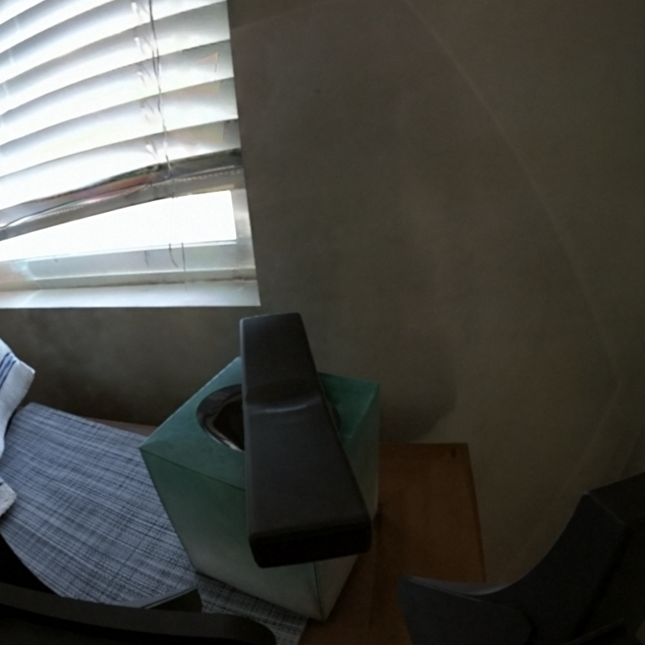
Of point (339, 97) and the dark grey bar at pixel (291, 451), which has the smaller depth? dark grey bar at pixel (291, 451)
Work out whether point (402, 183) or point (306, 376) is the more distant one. point (402, 183)
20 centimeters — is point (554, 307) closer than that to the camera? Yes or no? No.
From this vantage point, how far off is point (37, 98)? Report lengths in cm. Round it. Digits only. 39
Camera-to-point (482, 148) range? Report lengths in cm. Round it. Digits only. 34
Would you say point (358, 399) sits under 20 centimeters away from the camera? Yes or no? No.
